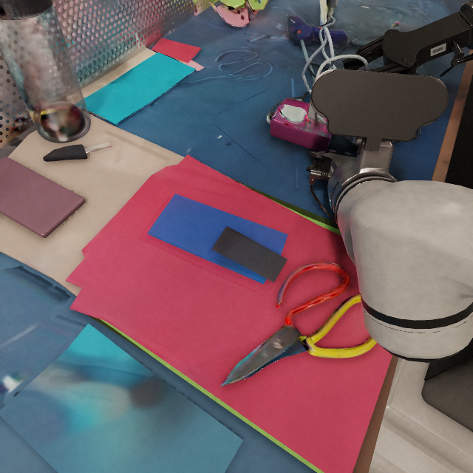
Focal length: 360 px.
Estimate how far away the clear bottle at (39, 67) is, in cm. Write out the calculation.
True size ≈ 16.3 cm
Edges: (24, 19), (63, 143)
Size in pixels = √((63 - 24)² + (143 - 19)²) = 130 px
Distance from the camera = focal length × true size / size in pixels = 360 × 16.3 / 130 = 45.1 cm
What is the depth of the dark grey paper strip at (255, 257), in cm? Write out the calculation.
True size ≈ 8.7 cm
Edges: (218, 237), (280, 271)
Size in pixels = √((280 - 218)² + (271 - 237)²) = 71 px
Distance from the camera = focal length × true size / size in pixels = 360 × 8.7 / 71 = 44.1 cm
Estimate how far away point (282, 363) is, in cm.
36.5
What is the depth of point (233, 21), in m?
0.770
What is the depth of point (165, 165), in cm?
52.2
